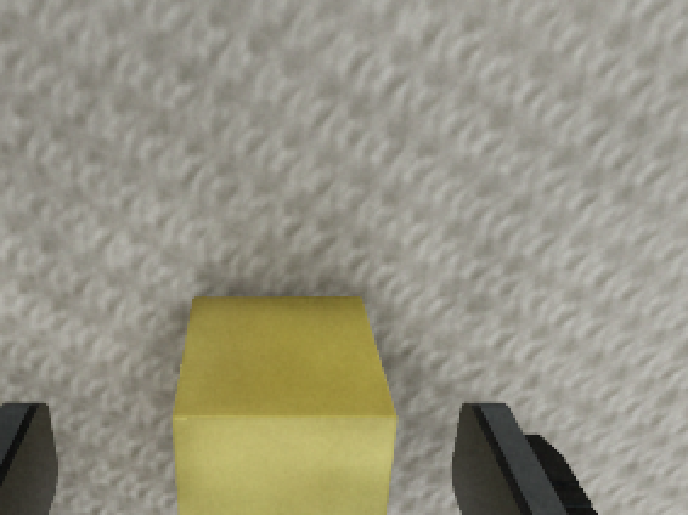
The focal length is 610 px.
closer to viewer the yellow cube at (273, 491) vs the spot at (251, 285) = The yellow cube at (273, 491).
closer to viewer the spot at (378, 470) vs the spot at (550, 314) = The spot at (378, 470).
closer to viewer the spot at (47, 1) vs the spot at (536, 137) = The spot at (47, 1).
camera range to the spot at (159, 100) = 107 millimeters.
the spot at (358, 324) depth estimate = 124 millimeters.
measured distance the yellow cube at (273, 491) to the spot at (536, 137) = 80 millimeters.
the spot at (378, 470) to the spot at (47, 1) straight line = 97 millimeters.
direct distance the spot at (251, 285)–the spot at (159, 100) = 43 millimeters.
